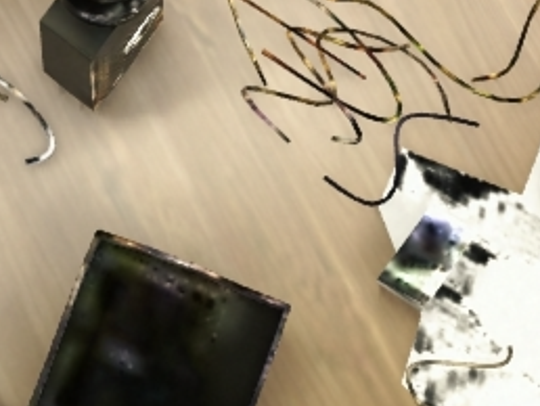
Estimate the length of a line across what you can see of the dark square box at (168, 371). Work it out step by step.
Actual size ≈ 18.4 cm
Opposite edges: (56, 329), (254, 404)
Size in the image = sqrt((254 - 56)^2 + (404 - 329)^2) = 212 px
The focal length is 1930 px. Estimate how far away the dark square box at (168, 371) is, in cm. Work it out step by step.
Depth = focal length * actual size / size in the image = 1930 * 18.4 / 212 = 167.5 cm
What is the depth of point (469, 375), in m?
1.838
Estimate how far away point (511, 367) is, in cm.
184.8
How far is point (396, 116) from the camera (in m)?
1.888
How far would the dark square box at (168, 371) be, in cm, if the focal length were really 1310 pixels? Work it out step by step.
Depth = focal length * actual size / size in the image = 1310 * 18.4 / 212 = 113.7 cm
